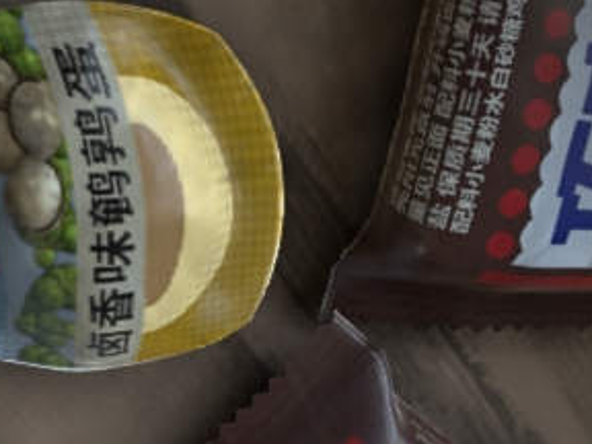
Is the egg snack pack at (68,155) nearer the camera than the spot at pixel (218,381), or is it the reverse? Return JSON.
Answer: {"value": "egg snack pack at (68,155)"}
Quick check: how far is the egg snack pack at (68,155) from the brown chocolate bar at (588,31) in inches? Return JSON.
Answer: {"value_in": 2.3}
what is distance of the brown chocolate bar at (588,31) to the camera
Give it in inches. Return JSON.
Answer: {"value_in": 6.6}
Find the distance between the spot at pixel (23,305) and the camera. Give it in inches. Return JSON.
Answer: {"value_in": 6.5}
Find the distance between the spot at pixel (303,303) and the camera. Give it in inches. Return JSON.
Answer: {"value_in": 7.5}
